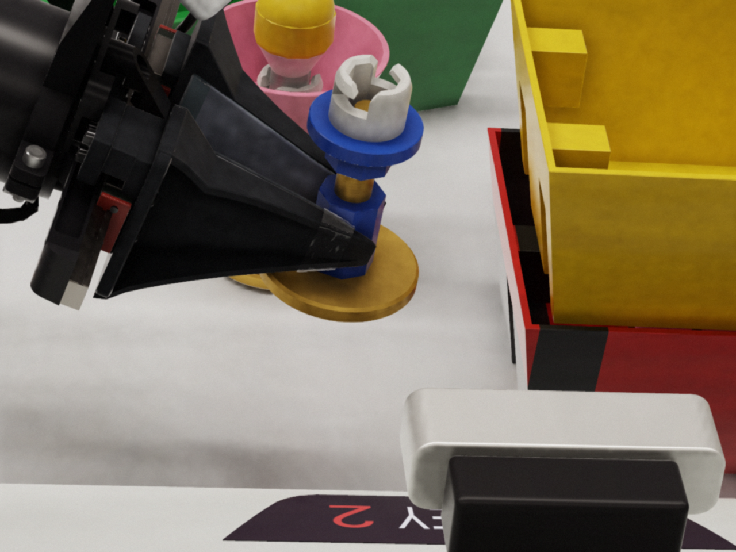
Give the depth of the point at (621,410) relative to the camera. Answer in cm.
70.7 cm
Work out how far the point at (438,299) is from the camera's viewpoint. Answer in cm.
108.3 cm
Tell me the distance from the camera to the point at (67,261). Answer in cm.
83.6 cm
how far away is the point at (655,253) from the camera in this shot
Answer in cm.
94.7 cm
Need depth of the point at (425,203) from the camera. Answer in cm.
113.6 cm
Give the depth of the point at (619,154) relative to the camera. Answer in cm.
104.9 cm
is the point at (78,172) closer than 40 cm to the camera
No
Measure the point at (67,261) to the point at (655,253), straight line. Answer in cm.
21.2 cm
